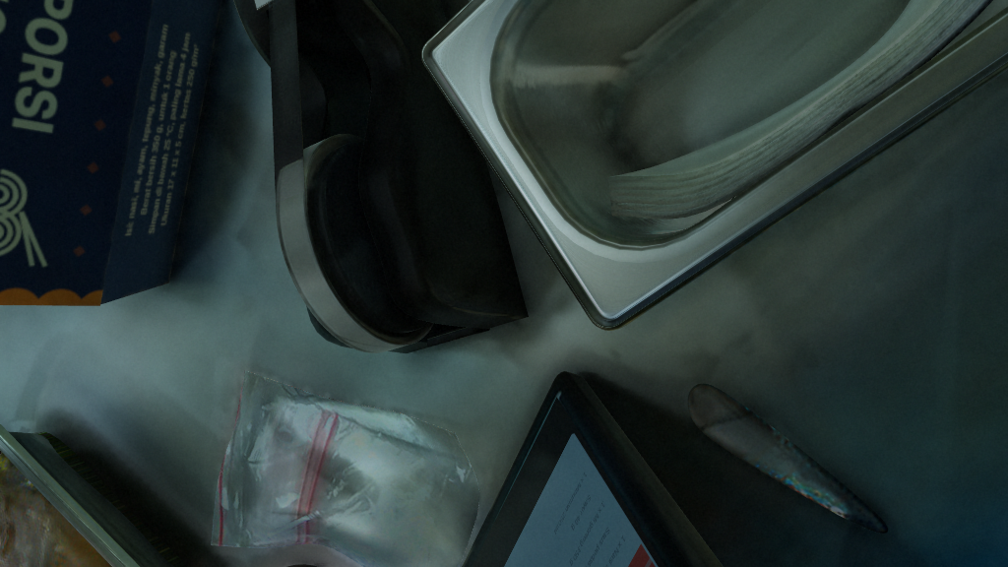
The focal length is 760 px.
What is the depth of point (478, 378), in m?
0.338
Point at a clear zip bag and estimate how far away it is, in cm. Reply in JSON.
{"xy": [382, 480], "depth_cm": 35.0}
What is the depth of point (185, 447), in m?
0.415
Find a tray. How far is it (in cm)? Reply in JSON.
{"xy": [25, 455], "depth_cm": 40.7}
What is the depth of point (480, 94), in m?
0.234
